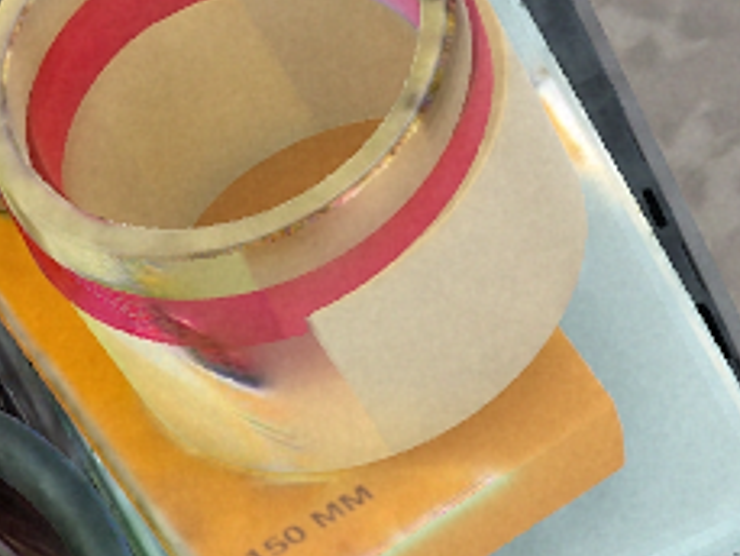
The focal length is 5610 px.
**For pixel (709,46) and the red-banded tape roll at (88,53), whose distance to the camera is larger?**
pixel (709,46)

**Can you tell how far pixel (454,360) is from the camera?**
1.041 metres

**Less than 2 metres between the lens and pixel (437,463)? Return a boolean.**
true

**0.7 metres — is pixel (512,324) closer than that to the camera? Return a boolean.**
false

